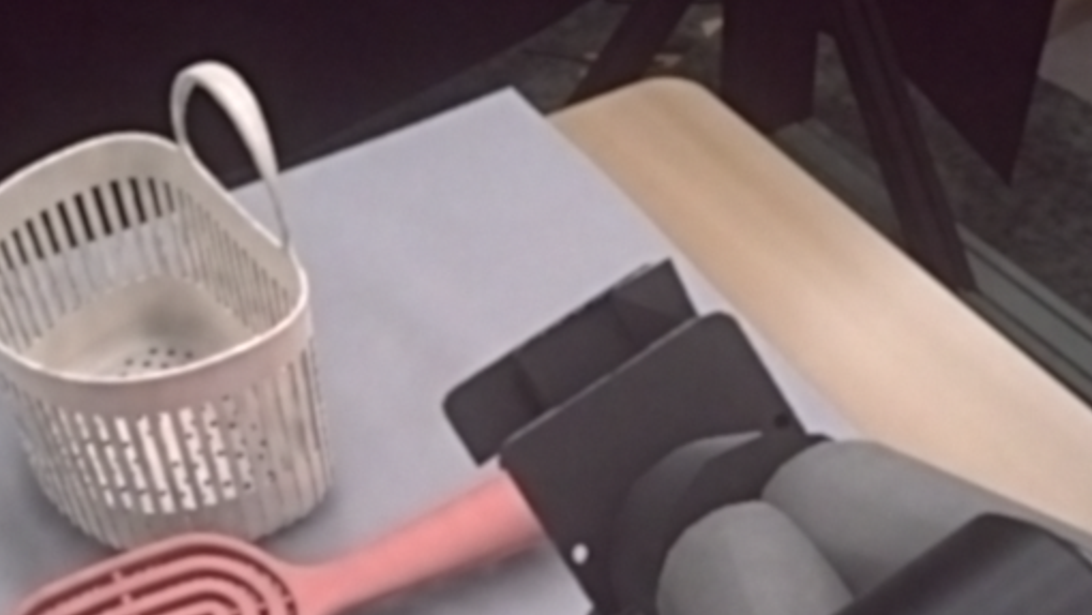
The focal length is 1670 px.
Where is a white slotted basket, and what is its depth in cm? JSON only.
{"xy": [264, 365], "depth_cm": 59.9}
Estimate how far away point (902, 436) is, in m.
0.701
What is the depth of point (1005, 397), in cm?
71.2
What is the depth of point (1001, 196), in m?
1.883
